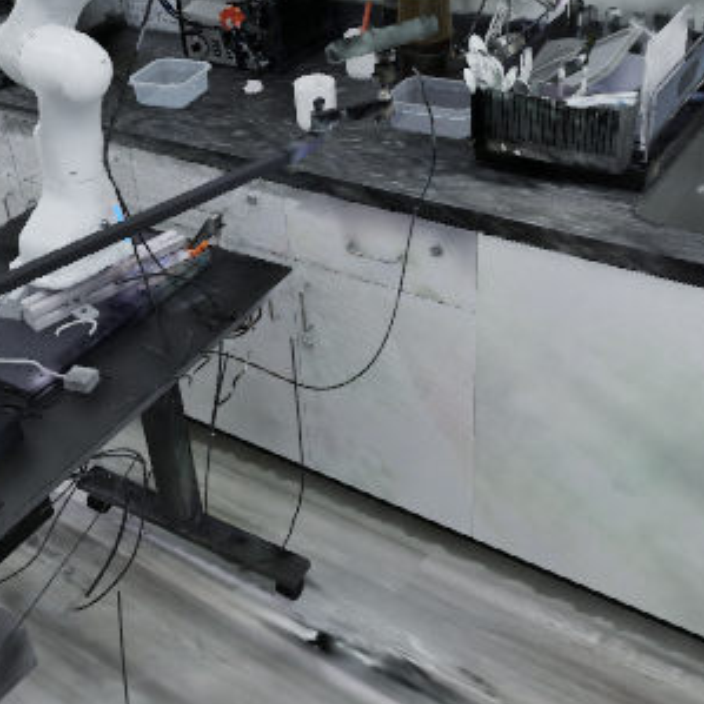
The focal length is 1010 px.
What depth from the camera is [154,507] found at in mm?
2269

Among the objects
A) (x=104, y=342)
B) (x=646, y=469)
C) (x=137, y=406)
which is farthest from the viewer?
(x=646, y=469)

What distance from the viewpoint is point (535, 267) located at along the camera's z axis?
1.668 meters

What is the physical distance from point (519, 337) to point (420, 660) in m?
0.692

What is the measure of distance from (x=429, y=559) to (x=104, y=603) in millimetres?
703

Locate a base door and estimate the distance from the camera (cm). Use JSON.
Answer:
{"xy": [373, 427], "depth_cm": 210.8}

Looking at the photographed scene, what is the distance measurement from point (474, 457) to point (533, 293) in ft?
1.391

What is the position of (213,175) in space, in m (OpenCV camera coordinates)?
(-0.275, -0.350, 1.963)

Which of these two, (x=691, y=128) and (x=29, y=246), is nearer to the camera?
(x=29, y=246)

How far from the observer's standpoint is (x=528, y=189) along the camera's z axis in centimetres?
171.1

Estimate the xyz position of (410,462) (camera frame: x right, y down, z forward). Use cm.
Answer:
(11.6, 22.4, 210.3)

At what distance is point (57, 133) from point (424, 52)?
0.809 metres

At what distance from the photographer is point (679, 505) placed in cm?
178.0

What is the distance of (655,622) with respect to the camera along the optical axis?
2082 millimetres

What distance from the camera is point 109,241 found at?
4.181 feet

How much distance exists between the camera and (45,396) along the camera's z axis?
1508 mm

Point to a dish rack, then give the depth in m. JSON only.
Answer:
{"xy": [556, 135], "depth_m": 1.646}

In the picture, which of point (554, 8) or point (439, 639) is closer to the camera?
point (554, 8)

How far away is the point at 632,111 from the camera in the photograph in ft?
5.196
